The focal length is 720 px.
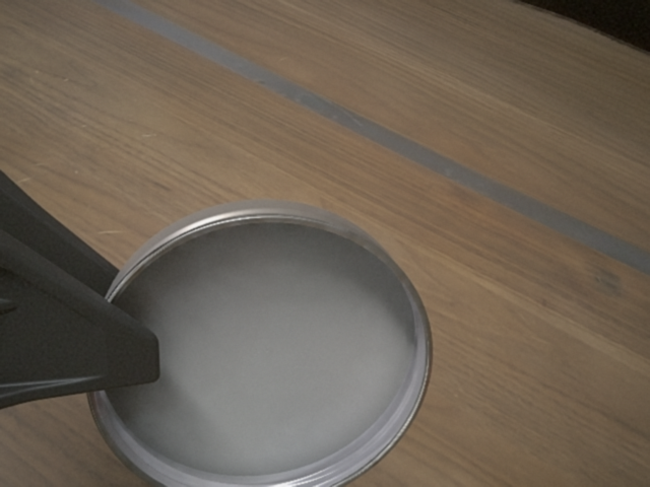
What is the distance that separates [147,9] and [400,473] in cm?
42.0

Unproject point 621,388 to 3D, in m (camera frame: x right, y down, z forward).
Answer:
(0.156, 0.076, 0.379)

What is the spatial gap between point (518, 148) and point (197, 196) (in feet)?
0.751

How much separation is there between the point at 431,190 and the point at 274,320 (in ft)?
0.981

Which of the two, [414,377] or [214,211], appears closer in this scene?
[214,211]

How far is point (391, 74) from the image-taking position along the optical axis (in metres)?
0.552

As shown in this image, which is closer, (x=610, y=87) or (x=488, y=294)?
(x=488, y=294)

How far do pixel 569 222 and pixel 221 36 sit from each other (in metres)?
0.298

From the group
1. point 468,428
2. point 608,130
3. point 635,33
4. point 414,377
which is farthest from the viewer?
point 635,33

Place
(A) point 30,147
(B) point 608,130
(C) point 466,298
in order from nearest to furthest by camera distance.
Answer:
(C) point 466,298 < (A) point 30,147 < (B) point 608,130

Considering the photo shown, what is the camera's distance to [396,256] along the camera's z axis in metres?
0.424

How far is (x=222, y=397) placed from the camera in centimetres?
19.2

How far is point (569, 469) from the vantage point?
0.344 m

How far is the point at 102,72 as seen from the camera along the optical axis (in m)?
0.511

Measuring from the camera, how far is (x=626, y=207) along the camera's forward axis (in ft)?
1.567

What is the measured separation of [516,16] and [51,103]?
400mm

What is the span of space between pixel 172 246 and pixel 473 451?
0.773 feet

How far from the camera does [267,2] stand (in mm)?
603

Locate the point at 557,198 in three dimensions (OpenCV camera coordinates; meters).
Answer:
(0.154, -0.030, 0.476)

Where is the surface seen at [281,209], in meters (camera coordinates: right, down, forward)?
(-0.010, -0.008, 0.167)

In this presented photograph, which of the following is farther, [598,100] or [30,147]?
[598,100]

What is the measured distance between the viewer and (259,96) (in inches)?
20.21

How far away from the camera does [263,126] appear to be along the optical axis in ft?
1.613
